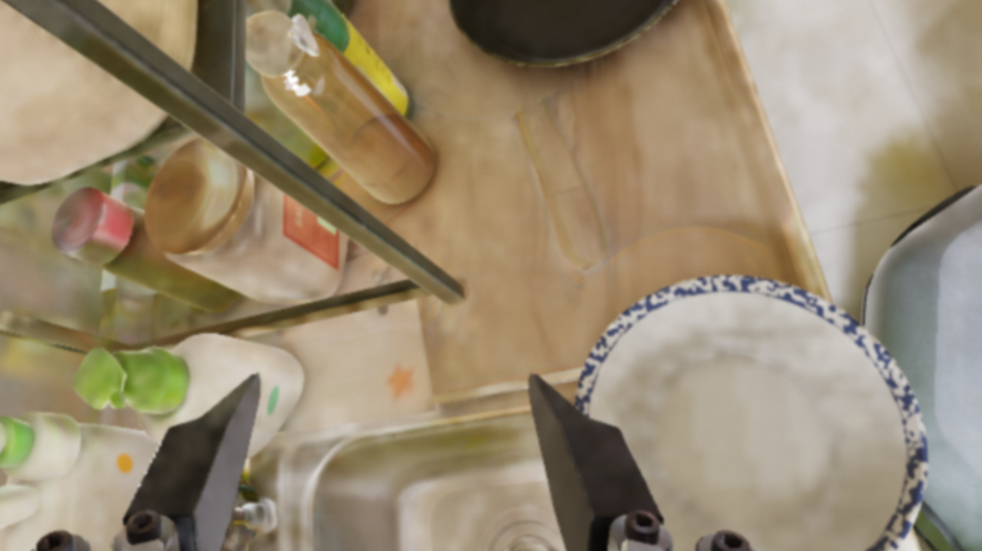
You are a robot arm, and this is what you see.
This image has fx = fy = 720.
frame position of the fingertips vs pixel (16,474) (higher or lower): higher
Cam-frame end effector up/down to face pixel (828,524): down
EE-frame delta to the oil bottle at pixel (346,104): 36 millimeters left, 10 millimeters up, 354 millimeters forward
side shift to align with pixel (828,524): 247 millimeters right
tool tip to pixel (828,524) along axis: 167 millimeters
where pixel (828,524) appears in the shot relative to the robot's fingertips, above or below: below
